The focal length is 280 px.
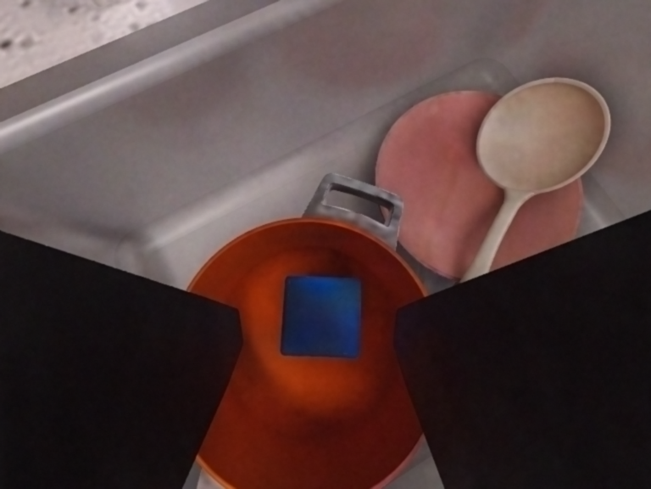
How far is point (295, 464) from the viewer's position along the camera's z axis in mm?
94

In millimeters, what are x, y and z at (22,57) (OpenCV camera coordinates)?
(-85, -52, 78)

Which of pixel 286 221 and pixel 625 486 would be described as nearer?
pixel 625 486

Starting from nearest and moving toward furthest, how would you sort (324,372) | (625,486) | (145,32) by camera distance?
(625,486) < (145,32) < (324,372)

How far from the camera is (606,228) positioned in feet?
0.066

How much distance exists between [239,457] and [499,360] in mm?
92

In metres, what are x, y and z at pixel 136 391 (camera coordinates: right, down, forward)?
(-0.024, 0.018, 0.035)

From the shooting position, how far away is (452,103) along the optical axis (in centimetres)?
14.2

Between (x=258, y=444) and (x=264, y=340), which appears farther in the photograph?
(x=264, y=340)

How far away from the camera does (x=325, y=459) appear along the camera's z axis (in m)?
0.096

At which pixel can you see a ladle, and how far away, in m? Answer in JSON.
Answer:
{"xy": [543, 135], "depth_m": 0.130}

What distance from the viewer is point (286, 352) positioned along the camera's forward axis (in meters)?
0.098

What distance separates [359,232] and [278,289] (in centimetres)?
5.7

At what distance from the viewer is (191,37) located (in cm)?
7.7

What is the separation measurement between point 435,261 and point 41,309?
12.6cm

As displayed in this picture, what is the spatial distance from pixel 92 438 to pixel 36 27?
0.372ft

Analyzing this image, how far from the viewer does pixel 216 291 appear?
4.14 inches

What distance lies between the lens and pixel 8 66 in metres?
0.078
